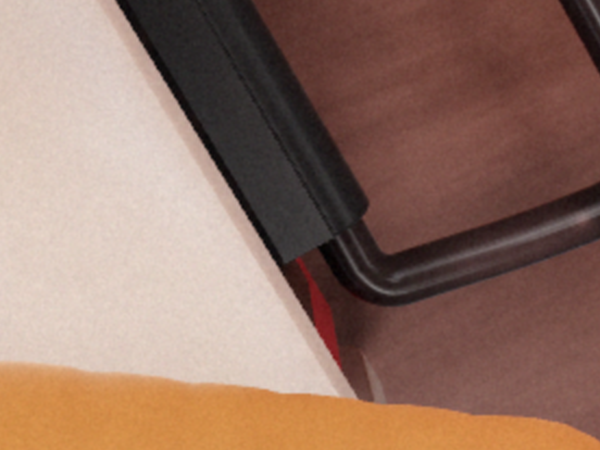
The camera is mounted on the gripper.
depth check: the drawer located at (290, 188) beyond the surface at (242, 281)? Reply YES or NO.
YES
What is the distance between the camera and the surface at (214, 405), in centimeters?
11.5 cm
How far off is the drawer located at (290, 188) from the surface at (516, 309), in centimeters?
7.4 cm
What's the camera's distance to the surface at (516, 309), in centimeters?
28.3 cm
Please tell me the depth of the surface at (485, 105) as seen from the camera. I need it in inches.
10.7 in
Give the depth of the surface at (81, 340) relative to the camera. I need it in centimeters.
16.9 cm
